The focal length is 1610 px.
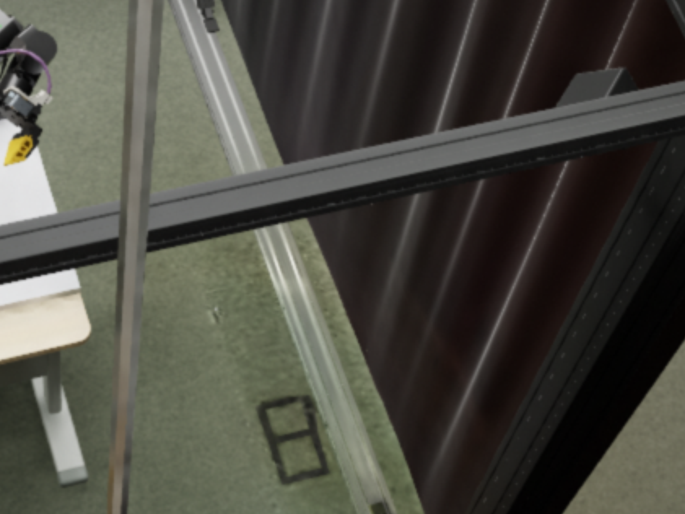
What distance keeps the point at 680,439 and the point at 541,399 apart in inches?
60.92

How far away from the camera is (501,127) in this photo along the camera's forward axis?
1.559 meters

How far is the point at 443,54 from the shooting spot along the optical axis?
8.611 ft

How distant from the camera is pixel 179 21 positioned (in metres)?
4.090

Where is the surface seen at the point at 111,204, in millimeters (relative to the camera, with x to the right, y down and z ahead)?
(-210, -48, 1453)

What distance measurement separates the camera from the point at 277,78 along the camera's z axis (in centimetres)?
351.0

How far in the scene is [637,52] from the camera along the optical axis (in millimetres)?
1947

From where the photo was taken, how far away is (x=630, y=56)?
6.435ft

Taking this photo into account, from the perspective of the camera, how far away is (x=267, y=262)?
12.383ft

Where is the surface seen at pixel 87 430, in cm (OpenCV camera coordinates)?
(-55.9, 37.9, 349.5)

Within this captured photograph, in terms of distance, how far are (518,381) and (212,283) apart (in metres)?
1.293

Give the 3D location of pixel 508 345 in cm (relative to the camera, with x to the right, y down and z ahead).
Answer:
(25.9, 13.9, 254.4)

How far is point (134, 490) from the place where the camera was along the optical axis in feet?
11.284

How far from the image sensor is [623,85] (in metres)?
1.743
